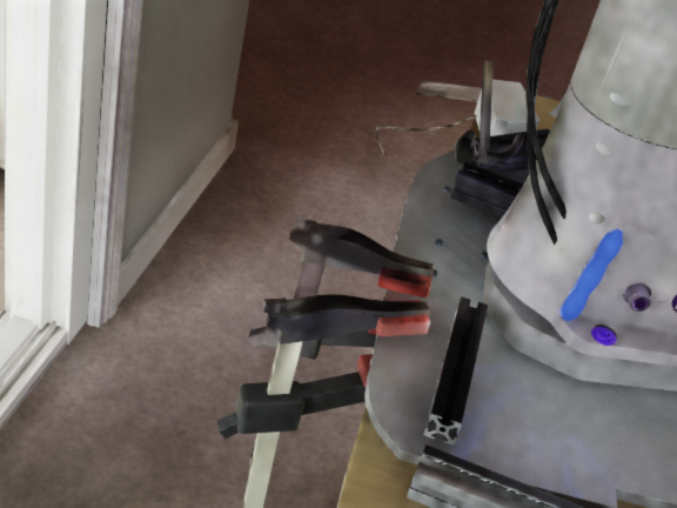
Compare the depth of point (18, 78) and point (254, 461). Which is farther? -> Point (18, 78)
Compare the depth of the black clamp at (302, 322) and point (273, 214). Which is farther? -> Point (273, 214)
Compare the depth of point (206, 378) and point (600, 224). Which is farther? -> Point (206, 378)
Depth of point (226, 429) from the viewer? A rough figure will do. -> 29 inches
Next, the distance between the black clamp at (302, 322) and point (407, 340). A rough figure will do. -> 3 inches
From the camera's point of view, is point (407, 340) more than 70 inches away? Yes or no? -> No
